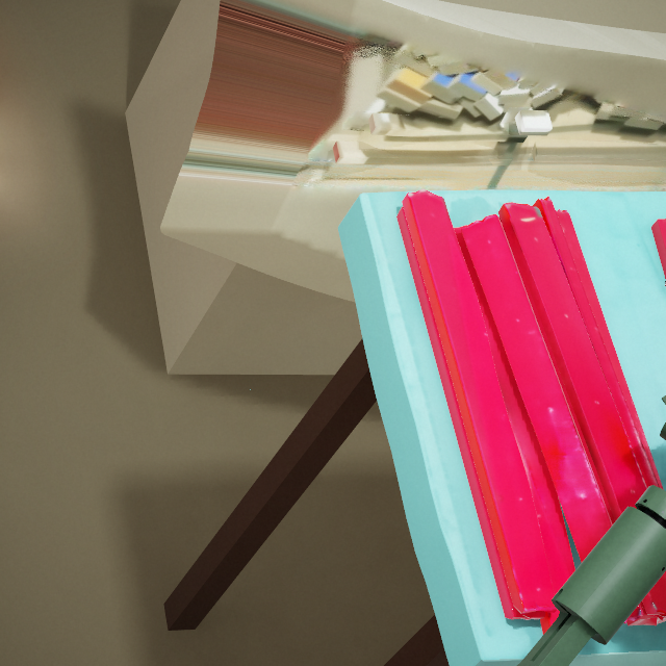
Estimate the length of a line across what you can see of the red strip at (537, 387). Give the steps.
Physical size ≈ 4.2 cm
Endpoints: (520, 394), (558, 380)
Apparent size = √((558 − 520)² + (394 − 380)²) = 40 px
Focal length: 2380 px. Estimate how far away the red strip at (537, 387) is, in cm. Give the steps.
Distance from the camera = focal length × physical size ÷ apparent size = 2380 × 4.2 ÷ 40 = 249.9 cm
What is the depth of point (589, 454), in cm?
240.7
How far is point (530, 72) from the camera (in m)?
2.837
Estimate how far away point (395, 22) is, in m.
2.782
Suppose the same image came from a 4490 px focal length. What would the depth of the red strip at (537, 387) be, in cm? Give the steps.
Distance from the camera = focal length × physical size ÷ apparent size = 4490 × 4.2 ÷ 40 = 471.4 cm
